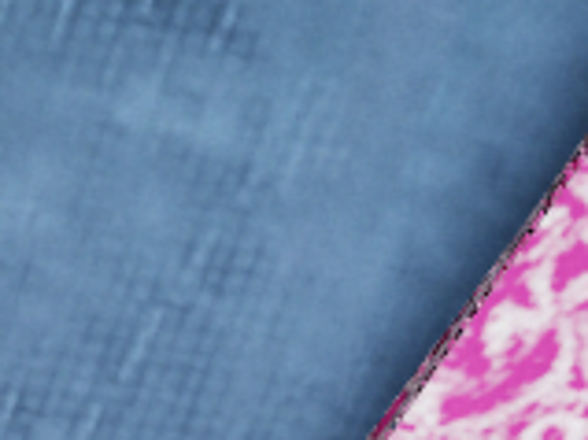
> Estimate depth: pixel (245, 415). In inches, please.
9.2
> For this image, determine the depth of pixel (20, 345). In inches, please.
9.0
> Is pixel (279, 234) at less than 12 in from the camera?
yes
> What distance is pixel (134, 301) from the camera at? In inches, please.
9.0
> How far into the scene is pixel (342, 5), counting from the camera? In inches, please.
8.6
